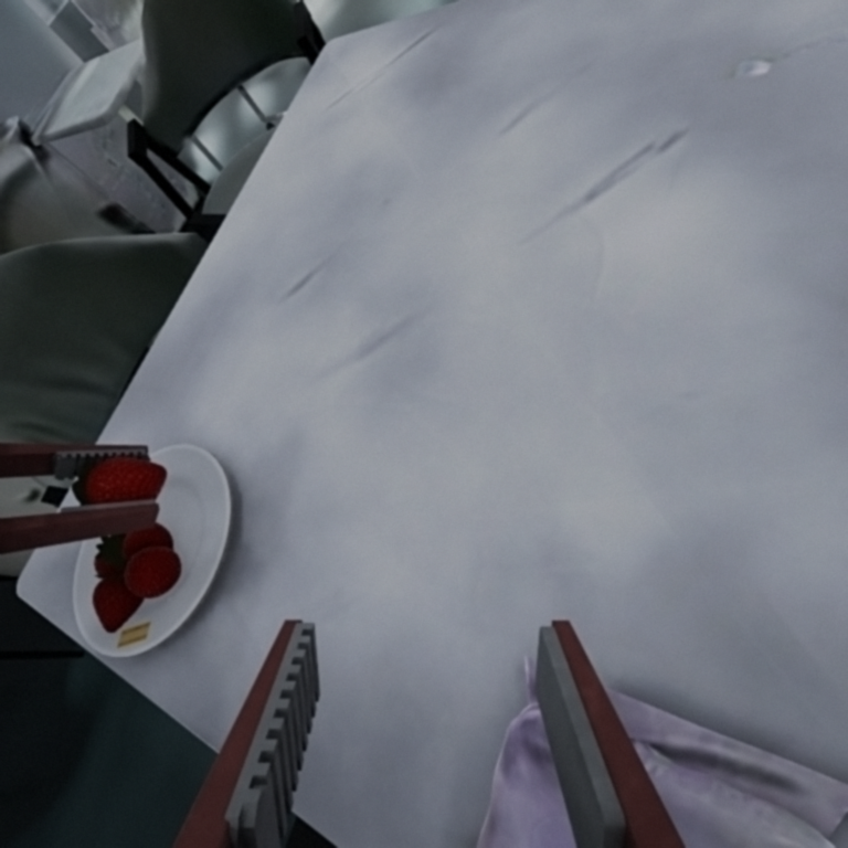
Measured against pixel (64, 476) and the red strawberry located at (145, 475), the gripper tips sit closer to the red strawberry located at (145, 475).
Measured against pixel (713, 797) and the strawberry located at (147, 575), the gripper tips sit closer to pixel (713, 797).
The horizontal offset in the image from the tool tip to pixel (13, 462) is 20.5 cm left.
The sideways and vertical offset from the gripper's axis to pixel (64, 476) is 19.3 cm left and 1.9 cm down.
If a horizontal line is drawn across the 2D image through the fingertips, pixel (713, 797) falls below it.
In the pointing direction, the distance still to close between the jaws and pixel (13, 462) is 13.5 cm.
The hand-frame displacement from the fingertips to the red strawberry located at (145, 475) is 14.8 cm left, 1.8 cm down and 14.7 cm forward.
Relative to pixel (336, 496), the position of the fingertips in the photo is lower.
